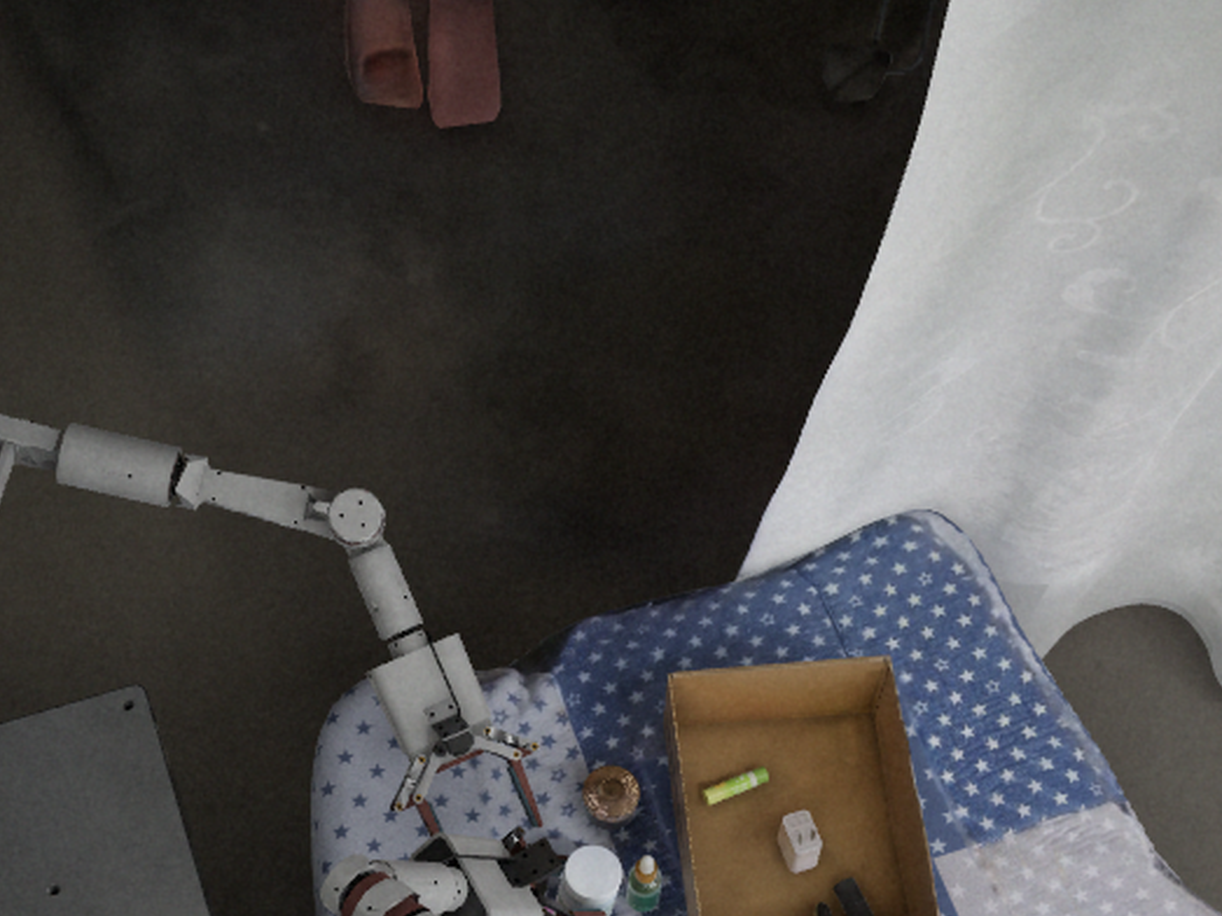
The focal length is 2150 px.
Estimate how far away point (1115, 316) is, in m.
1.792
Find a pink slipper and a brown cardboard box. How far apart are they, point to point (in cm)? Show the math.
Pink slipper: at (463, 19), depth ≈ 300.2 cm
Brown cardboard box: at (849, 734), depth ≈ 204.1 cm
Offset across the image ≈ 105.0 cm
Depth offset = 300.2 − 204.1 = 96.1 cm
Distance = √(offset across the image² + depth offset²) = √(105.0² + 96.1²) = 142.3 cm
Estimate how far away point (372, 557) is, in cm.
190.1
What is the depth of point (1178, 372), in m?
1.888
